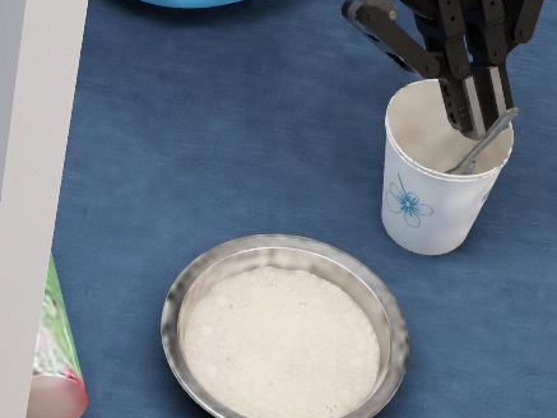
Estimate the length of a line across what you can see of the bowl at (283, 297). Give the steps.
Real span ≈ 13.5 cm
Edge pixels: (162, 337), (407, 337)
Apparent span = 407 - 162 = 245 px
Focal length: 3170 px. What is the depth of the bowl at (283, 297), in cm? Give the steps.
Depth = focal length * real span / apparent span = 3170 * 13.5 / 245 = 174.7 cm
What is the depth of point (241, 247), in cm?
176.1
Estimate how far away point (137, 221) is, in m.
1.805
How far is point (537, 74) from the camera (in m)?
1.929
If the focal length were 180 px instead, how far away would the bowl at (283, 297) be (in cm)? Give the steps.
Depth = focal length * real span / apparent span = 180 * 13.5 / 245 = 9.9 cm
